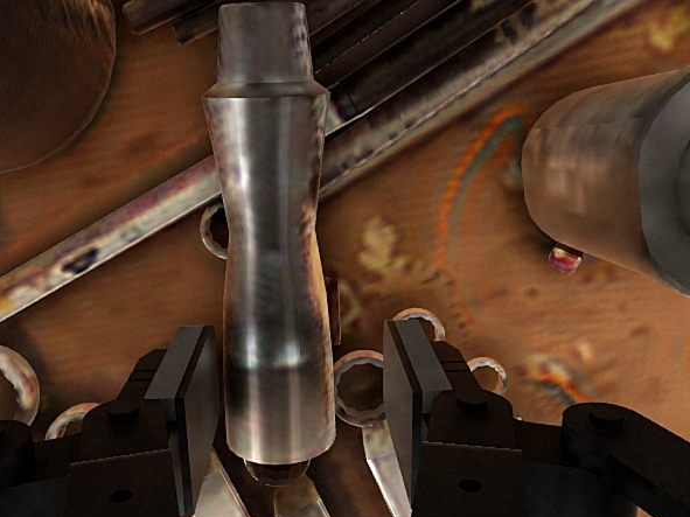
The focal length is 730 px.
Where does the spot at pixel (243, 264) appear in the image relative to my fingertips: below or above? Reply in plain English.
The spot at pixel (243, 264) appears above the fingertips in the image.
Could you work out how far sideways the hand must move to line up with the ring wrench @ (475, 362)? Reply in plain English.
The off-center distance of the ring wrench @ (475, 362) from the gripper centerline is 41mm to the right.
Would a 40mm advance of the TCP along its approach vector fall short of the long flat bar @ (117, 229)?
No.
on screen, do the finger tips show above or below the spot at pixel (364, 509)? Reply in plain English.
The finger tips appear above the spot at pixel (364, 509) in the picture.
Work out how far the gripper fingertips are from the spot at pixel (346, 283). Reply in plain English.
The spot at pixel (346, 283) sits 30mm from the gripper's fingertips.
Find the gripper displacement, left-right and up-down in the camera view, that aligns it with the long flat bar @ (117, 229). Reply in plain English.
The alignment correction needed for the long flat bar @ (117, 229) in the end effector's frame is 40mm to the left and 27mm up.
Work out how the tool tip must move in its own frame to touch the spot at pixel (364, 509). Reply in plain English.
Along the gripper's own axes, the spot at pixel (364, 509) is offset from the fingertips by 16mm to the right, 45mm down and 18mm forward.
